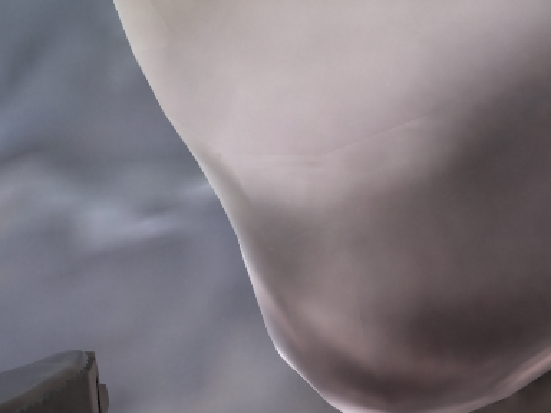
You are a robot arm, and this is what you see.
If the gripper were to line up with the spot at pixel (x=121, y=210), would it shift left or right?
left
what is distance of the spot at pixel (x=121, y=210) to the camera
15 centimetres
